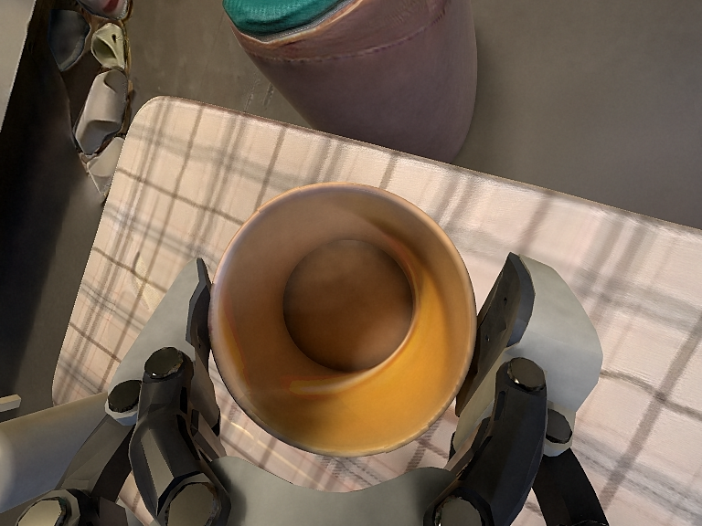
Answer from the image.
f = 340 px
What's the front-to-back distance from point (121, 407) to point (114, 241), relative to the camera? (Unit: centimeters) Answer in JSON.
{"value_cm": 30.4}
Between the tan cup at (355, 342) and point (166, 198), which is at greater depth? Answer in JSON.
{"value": "point (166, 198)"}
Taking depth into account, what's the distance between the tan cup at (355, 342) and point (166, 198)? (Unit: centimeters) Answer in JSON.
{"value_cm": 27.8}
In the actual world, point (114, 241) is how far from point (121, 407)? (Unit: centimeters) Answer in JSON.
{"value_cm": 37.6}
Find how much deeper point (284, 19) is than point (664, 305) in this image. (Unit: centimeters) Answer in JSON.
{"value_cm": 16.3}
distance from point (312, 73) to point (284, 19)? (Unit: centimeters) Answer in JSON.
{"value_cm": 5.8}
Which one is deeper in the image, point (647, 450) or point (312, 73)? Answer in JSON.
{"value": "point (312, 73)"}
